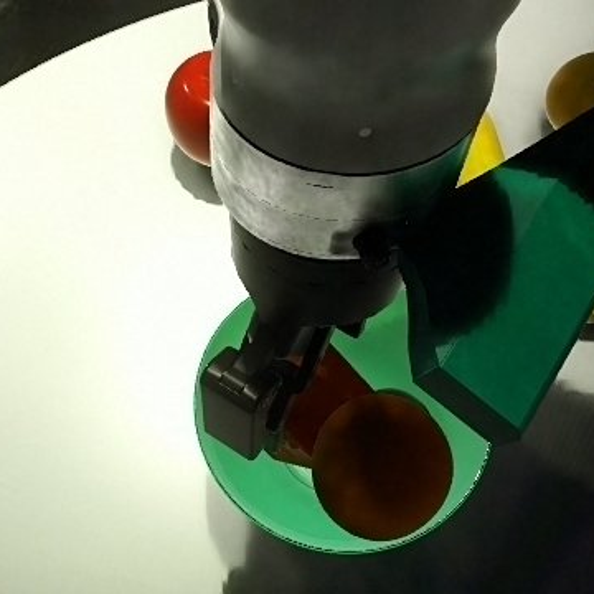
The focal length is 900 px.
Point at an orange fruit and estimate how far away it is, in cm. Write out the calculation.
Pixel: (383, 495)
Opposite edges: (330, 415), (432, 517)
Size in pixels = √((432 − 330)² + (517 − 415)²) = 144 px
True size ≈ 6.8 cm
Distance from the camera = focal length × true size / size in pixels = 900 × 6.8 / 144 = 42.5 cm
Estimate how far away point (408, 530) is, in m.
0.43
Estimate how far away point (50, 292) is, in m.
0.60
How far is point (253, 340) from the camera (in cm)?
37.3
